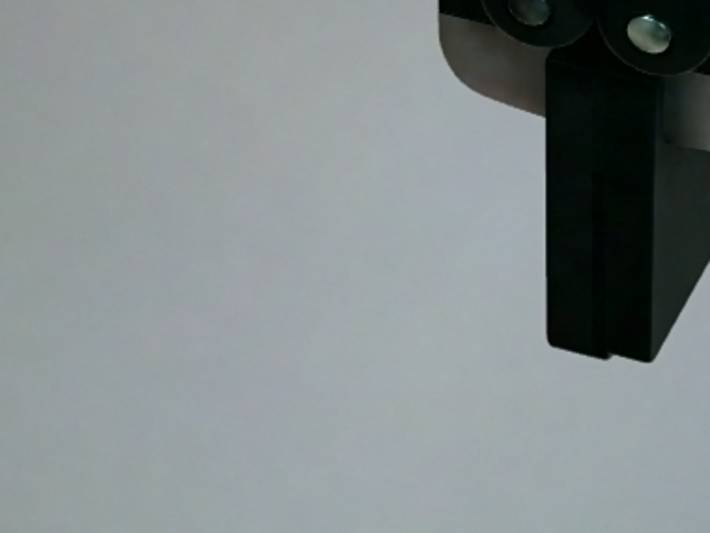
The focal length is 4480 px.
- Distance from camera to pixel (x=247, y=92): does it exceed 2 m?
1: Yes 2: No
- 2
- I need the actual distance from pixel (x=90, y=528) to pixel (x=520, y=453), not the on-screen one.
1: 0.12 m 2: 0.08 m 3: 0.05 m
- 2
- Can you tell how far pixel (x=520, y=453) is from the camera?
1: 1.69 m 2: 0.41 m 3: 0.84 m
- 3
